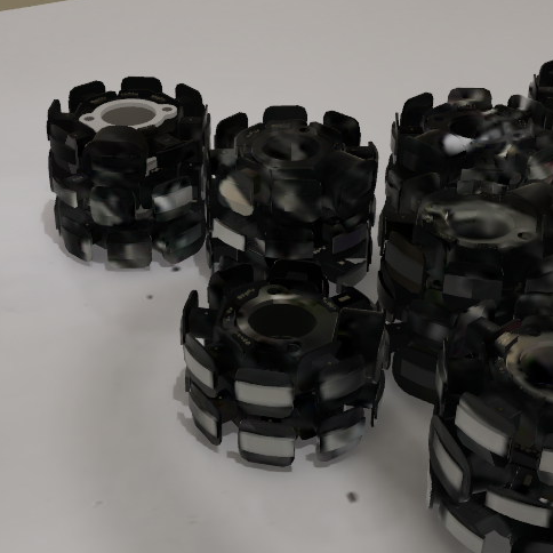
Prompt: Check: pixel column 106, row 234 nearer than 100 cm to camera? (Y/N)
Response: Y

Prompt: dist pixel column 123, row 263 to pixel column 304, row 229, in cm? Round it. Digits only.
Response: 11

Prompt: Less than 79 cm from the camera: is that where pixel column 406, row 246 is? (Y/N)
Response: Y

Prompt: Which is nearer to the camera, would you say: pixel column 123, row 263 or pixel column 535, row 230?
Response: pixel column 535, row 230

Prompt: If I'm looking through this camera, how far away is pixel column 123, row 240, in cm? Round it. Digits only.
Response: 55

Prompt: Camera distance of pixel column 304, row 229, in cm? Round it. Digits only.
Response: 51

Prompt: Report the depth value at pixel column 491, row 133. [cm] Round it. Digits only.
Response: 56

